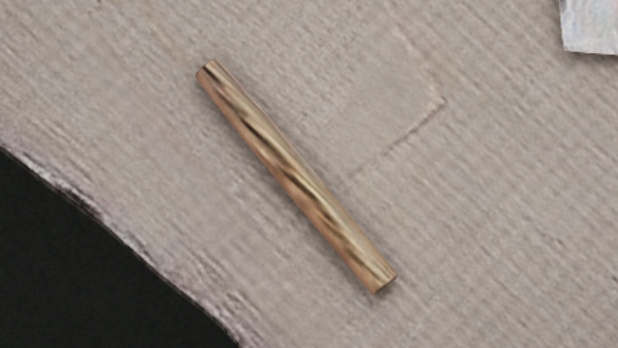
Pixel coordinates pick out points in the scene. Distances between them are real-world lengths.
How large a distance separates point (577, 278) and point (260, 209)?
0.193 m

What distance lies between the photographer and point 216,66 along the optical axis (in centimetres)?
175.3

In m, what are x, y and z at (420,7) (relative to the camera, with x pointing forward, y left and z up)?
(1.776, -0.067, 0.100)

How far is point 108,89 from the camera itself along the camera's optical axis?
1.771 m

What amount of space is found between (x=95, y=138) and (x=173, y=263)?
8.9cm

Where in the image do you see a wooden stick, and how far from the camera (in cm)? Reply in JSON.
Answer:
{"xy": [210, 76], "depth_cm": 175.2}

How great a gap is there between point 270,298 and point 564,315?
0.572ft

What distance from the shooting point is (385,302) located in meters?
1.747

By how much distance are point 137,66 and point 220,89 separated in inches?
2.28

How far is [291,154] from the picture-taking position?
174.3 cm

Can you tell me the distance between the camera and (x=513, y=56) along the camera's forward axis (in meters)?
1.771

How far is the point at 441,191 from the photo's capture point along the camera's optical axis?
1.758m

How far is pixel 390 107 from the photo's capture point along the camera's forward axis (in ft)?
5.798

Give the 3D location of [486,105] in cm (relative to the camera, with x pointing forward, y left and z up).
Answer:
(176.6, -10.7, 4.1)

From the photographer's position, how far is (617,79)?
1767mm
